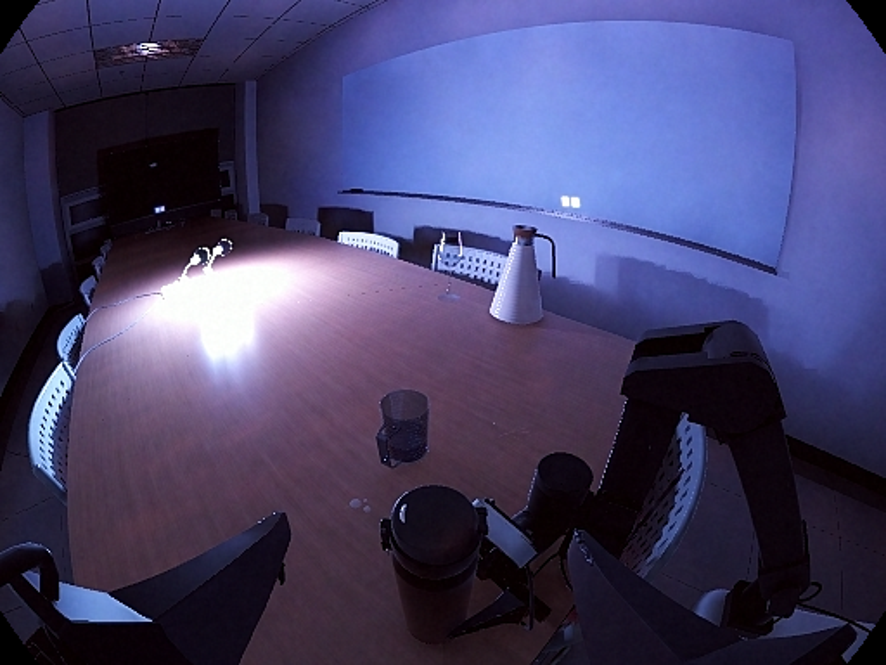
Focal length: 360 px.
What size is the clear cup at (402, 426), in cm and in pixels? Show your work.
Actual size ≈ 11.8 cm
Edge pixels: (401, 464), (404, 389)
Size in pixels = √((404 - 401)² + (464 - 389)²) = 75 px
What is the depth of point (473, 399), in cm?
70.1
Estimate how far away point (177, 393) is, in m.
0.651
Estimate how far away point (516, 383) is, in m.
0.752
